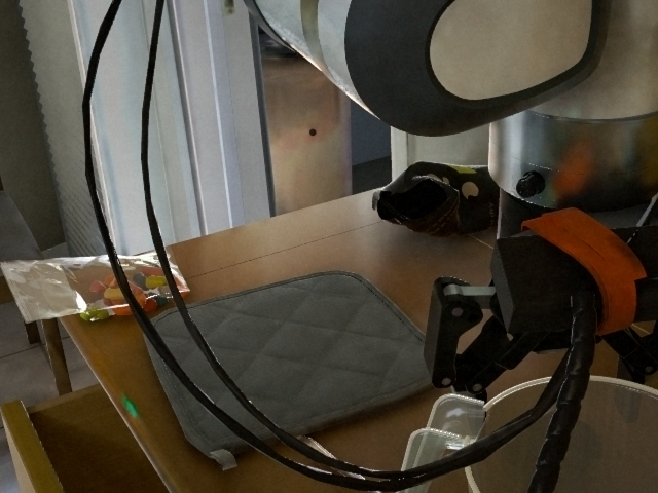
Going by depth from the camera, is the black snack bag at x=416, y=192 the nearer one relative to the surface at x=423, y=46? Reply YES or NO.
NO
Going by depth from the camera, is the surface at x=597, y=280 the nearer one relative to the surface at x=94, y=477? Reply YES or NO.
YES
Going by depth from the camera, is the surface at x=176, y=336 the nearer one relative to the surface at x=102, y=242? Reply YES or NO.
YES
More than 300 cm between the camera and the surface at x=102, y=86? Reply YES or NO.
NO
What's the distance to the surface at x=195, y=233 from the camera position, in centimeters?
201.3 cm
